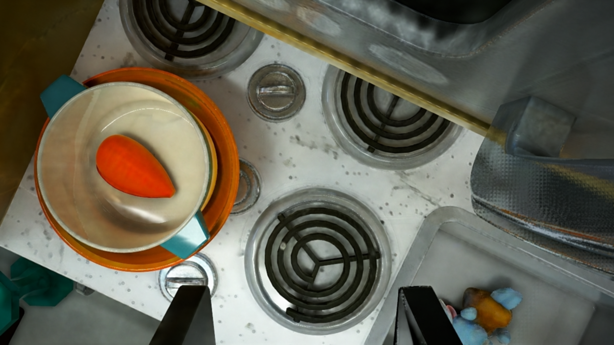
**Question:** How far back from the lens is pixel column 206, row 123?
**Answer:** 14.1 inches

**Question:** whats closer to the camera pixel column 397, row 322 or the orange toy carrot @ column 129, row 170
**Answer:** pixel column 397, row 322

**Question:** Tell me the distance from the viewpoint to the hob knob @ column 274, row 85.
**Answer:** 14.6 inches

**Question:** How far is pixel column 166, row 87 from me, looking through this camera?
**Answer:** 13.5 inches

**Question:** Is it more than 29 inches from the camera to pixel column 27, row 98? Write 1 for yes and 0 for no.
**Answer:** 0

**Question:** Depth to pixel column 200, row 30, please.
**Answer:** 14.8 inches

